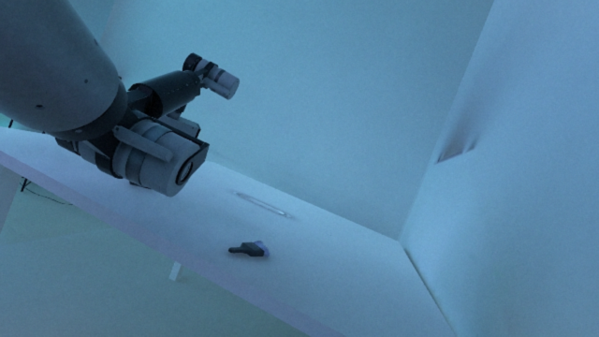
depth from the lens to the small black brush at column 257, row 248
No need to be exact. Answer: about 55cm
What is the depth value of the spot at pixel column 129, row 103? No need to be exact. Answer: about 40cm
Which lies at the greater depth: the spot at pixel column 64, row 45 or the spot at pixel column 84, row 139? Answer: the spot at pixel column 84, row 139
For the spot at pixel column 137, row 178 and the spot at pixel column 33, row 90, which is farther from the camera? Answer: the spot at pixel column 137, row 178
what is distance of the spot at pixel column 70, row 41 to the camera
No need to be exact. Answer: about 17cm
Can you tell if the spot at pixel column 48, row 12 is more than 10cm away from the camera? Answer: yes
